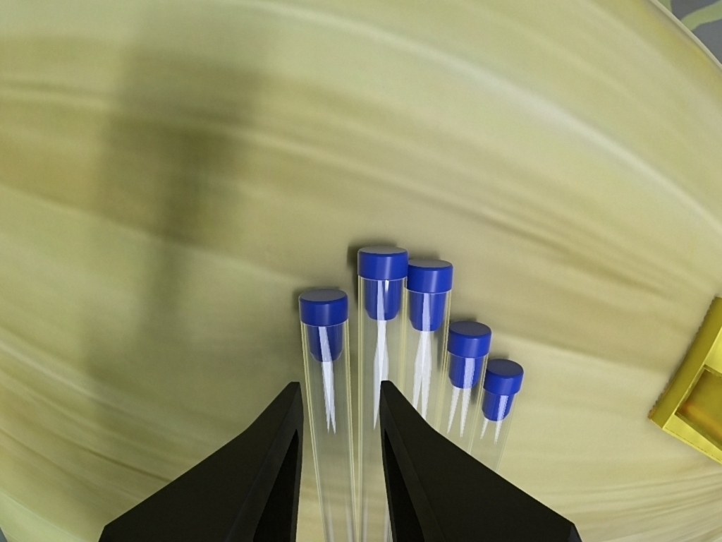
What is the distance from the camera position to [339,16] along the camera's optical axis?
107 millimetres

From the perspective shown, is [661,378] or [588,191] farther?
[661,378]

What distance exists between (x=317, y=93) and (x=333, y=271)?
60 millimetres

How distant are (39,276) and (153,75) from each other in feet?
0.316

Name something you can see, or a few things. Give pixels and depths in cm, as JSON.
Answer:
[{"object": "clear test tube", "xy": [340, 520], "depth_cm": 13.4}]

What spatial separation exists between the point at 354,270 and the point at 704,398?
20.1cm

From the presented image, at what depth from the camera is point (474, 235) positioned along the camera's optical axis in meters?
0.128

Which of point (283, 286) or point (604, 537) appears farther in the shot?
point (604, 537)

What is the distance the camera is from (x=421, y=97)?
0.116 m

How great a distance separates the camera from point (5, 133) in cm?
10.2

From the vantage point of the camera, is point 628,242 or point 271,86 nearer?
point 271,86

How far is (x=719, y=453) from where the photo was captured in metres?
0.166

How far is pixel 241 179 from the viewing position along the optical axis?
11.8 cm

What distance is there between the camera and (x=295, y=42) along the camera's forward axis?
0.356 ft

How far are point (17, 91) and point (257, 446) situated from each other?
17.4cm

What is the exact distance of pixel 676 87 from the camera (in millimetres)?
119

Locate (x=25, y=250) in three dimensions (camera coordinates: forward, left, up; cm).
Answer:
(11.4, 14.5, 0.9)

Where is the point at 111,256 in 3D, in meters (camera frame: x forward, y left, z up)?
(0.119, 0.094, 0.005)
